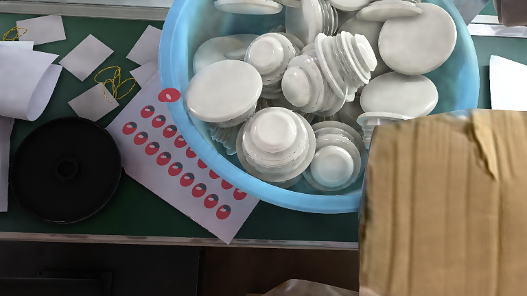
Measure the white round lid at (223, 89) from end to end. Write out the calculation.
True span ≈ 7.8 cm
Edges: (211, 125), (234, 59)
Span in the image = sqrt((234 - 211)^2 + (125 - 59)^2) = 70 px
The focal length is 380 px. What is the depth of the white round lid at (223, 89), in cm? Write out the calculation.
Depth = focal length * true span / span in the image = 380 * 7.8 / 70 = 42.3 cm
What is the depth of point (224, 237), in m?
0.49
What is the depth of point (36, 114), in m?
0.52
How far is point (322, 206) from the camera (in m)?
0.37
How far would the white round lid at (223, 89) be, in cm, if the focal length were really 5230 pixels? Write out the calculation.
Depth = focal length * true span / span in the image = 5230 * 7.8 / 70 = 582.8 cm
